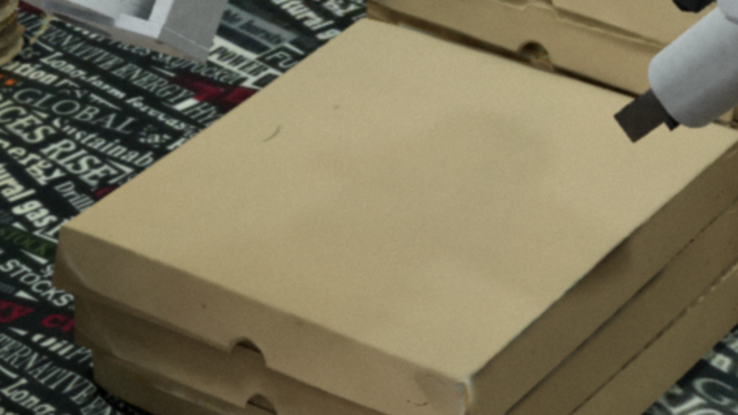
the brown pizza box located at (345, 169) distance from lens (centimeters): 172
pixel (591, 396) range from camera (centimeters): 165
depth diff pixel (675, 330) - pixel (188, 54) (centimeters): 53
